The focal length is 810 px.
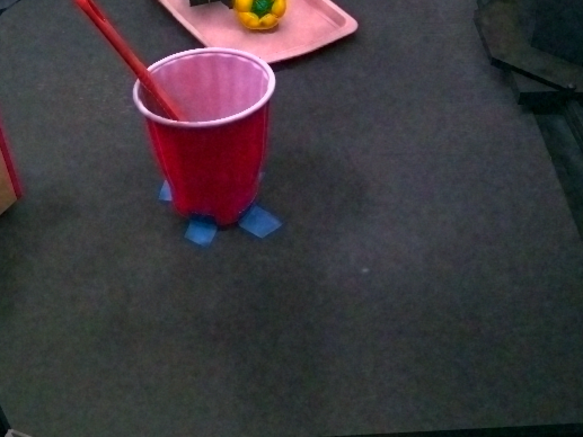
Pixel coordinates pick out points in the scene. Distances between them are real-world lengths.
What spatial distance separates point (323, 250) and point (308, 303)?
0.053 meters

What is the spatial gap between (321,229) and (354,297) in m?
0.073

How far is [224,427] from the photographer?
49.9 cm

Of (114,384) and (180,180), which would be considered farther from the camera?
(180,180)

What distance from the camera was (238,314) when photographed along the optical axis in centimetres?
56.4

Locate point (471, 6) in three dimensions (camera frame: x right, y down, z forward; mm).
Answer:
(193, -228, 870)

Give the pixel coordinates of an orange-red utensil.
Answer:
(104, 25)

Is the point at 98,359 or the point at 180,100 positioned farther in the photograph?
the point at 180,100

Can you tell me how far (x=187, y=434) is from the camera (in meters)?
0.496

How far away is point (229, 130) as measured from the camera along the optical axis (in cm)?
55.2

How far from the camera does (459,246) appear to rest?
1.996ft

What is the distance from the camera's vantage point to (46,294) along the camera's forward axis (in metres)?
0.581

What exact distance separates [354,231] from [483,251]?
9.7cm

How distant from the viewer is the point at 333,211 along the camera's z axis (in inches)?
25.15

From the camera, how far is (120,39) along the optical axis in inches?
21.73

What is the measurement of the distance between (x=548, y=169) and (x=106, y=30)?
14.50 inches

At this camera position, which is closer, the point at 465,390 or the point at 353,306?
the point at 465,390

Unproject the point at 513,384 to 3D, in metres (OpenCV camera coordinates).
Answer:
(0.141, 0.106, 0.518)
